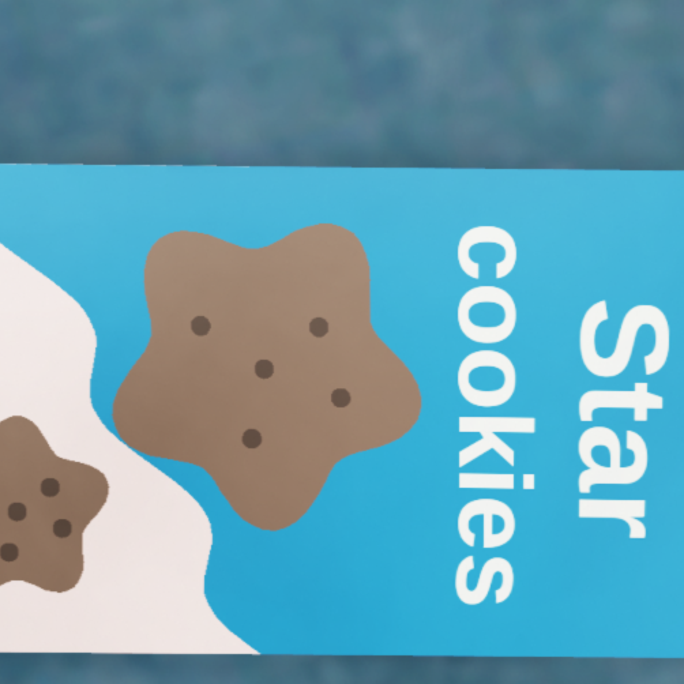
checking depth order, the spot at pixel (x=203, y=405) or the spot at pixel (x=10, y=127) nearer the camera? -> the spot at pixel (x=203, y=405)
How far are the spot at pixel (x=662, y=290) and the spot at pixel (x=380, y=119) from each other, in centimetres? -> 7.2cm
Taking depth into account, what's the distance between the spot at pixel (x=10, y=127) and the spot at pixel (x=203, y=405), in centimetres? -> 8.3cm
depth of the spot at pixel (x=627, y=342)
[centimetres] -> 17.1cm
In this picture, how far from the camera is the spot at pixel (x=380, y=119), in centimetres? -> 19.9cm
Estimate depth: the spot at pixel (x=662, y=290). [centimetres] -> 17.0cm
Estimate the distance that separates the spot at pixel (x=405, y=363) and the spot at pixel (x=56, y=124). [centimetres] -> 9.8cm
